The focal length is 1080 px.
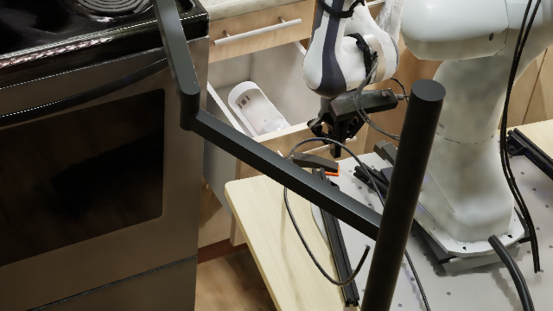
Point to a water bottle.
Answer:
[262, 117]

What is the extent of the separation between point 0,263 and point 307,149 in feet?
2.207

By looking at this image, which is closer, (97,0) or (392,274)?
(392,274)

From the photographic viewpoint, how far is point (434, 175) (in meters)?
1.638

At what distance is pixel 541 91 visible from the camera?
8.331ft

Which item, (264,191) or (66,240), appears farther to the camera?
(66,240)

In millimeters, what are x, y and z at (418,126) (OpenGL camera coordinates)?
(145, 29, -1104)

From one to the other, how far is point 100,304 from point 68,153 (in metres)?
0.497

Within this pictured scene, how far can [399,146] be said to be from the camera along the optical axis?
44.89 inches

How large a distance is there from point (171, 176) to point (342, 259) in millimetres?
762

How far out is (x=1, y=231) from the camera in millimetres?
2165

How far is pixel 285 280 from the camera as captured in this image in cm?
161.8

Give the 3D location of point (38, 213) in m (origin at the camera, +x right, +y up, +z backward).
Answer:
(-0.479, -0.117, -2.182)

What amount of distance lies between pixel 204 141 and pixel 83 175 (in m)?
0.317

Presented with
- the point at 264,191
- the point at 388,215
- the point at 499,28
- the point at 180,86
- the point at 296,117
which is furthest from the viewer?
the point at 296,117

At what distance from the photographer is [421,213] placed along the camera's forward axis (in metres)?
1.677

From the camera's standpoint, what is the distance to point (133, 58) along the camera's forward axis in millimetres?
2033

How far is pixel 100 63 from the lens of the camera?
2.006 meters
